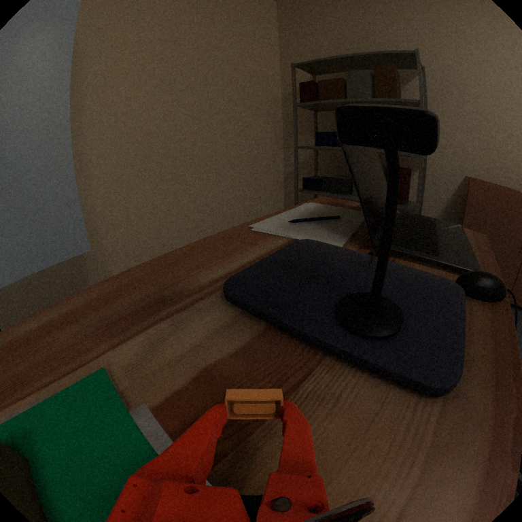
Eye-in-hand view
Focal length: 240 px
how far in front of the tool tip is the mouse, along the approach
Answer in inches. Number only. 4.9
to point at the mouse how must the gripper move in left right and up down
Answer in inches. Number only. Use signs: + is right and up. [13.7, 1.4]
